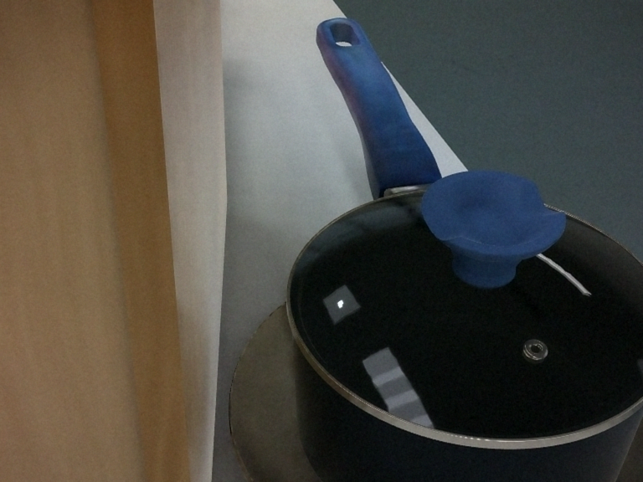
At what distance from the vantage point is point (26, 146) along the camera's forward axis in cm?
30.4

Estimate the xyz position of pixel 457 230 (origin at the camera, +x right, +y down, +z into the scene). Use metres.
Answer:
(0.058, -0.004, 0.467)

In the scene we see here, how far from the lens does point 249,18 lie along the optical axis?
0.92 metres

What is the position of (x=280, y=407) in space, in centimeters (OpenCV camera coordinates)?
(-2.1, 8.4, 55.8)

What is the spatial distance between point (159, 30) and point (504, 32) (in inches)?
94.54

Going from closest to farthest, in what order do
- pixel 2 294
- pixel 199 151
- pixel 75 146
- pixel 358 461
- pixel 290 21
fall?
1. pixel 75 146
2. pixel 2 294
3. pixel 199 151
4. pixel 358 461
5. pixel 290 21

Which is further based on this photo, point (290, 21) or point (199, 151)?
point (290, 21)

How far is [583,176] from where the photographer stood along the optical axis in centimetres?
212.3

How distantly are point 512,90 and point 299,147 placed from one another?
168.8 cm

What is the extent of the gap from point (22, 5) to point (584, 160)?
6.518 feet

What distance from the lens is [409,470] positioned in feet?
1.50

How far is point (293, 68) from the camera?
33.79 inches

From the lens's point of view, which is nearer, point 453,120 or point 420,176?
point 420,176

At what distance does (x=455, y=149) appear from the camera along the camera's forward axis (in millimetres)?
2180

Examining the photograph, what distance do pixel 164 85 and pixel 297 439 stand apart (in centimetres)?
28.1

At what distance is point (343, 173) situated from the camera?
29.30 inches

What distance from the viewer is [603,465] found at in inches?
18.56
